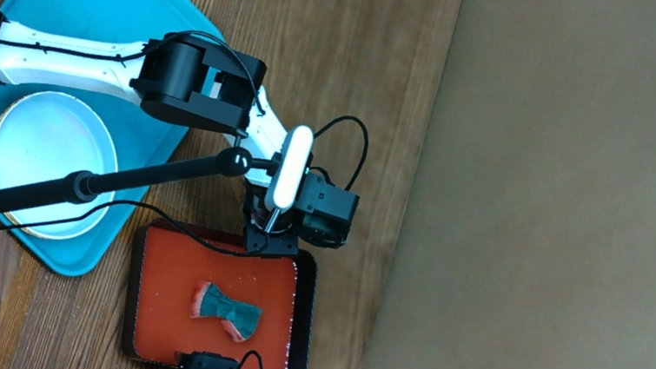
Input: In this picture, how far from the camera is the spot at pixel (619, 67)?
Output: 4.31 m.
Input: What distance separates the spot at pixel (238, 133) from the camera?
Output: 3.36 m.
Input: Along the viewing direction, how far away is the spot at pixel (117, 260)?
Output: 4.29 m.
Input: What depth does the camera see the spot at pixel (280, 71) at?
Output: 4.47 m.
